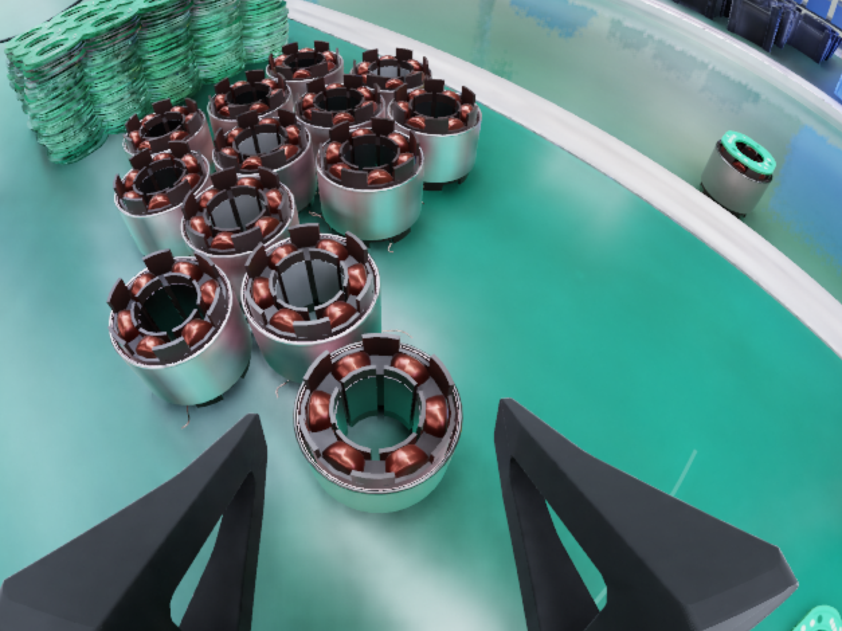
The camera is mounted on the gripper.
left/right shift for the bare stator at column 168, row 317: 8 cm to the left
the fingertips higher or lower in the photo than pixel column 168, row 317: lower
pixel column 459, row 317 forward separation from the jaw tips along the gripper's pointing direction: 7 cm
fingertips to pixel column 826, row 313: 25 cm
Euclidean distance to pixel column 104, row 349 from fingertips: 13 cm
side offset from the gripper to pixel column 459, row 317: 3 cm to the right
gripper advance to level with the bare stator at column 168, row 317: 5 cm
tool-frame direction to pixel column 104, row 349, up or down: down
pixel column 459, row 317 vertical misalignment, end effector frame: 1 cm down
